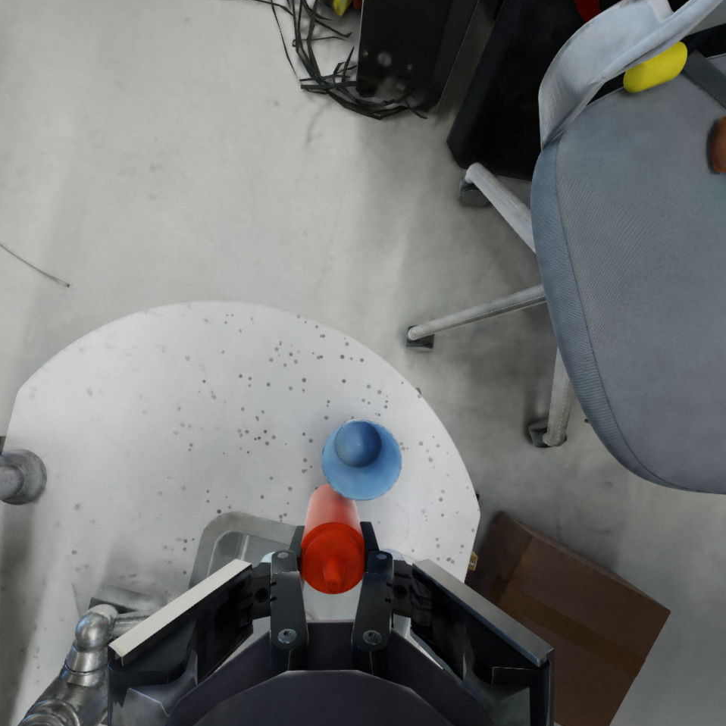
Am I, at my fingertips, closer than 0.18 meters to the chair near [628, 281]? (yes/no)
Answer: No.
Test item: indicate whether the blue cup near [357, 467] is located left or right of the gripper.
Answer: right
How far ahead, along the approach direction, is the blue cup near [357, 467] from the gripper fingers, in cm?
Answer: 7.2
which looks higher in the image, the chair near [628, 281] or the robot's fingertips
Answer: The chair near [628, 281].
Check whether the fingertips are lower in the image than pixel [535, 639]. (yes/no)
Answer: No.
